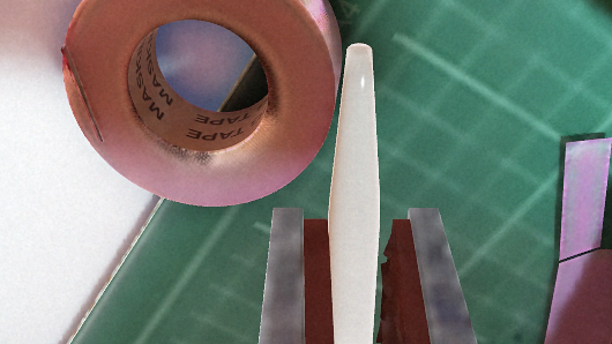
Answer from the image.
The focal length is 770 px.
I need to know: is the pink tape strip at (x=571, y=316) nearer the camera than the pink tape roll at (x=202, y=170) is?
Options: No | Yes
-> No
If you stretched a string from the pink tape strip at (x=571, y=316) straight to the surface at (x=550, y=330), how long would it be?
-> 0.006 m
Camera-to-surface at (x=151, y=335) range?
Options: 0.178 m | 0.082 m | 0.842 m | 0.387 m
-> 0.178 m
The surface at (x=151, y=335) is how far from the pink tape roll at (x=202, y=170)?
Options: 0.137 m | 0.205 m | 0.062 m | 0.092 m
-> 0.062 m
